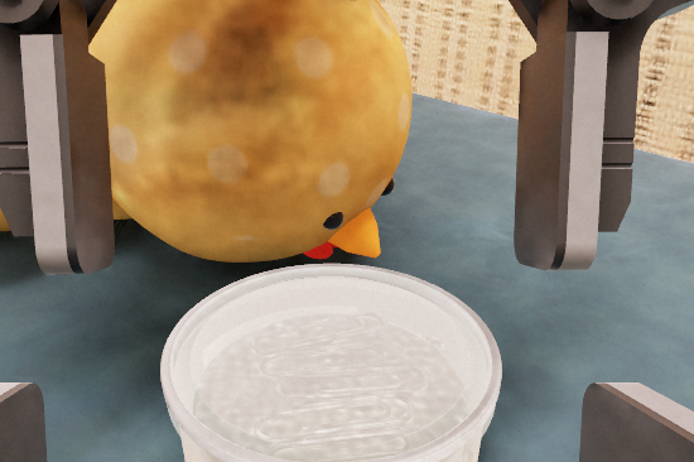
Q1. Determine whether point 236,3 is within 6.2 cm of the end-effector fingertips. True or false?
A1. false

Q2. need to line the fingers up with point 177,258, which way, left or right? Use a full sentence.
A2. For alignment with point 177,258, the direction of travel is left.

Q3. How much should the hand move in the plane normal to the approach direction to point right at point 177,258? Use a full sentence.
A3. The sideways and vertical offset from the gripper's axis to point 177,258 is 1.8 in to the left and 0.8 in up.

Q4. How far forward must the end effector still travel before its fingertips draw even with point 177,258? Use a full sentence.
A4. The fingertips would draw even with point 177,258 after a forward move of 4.6 in.

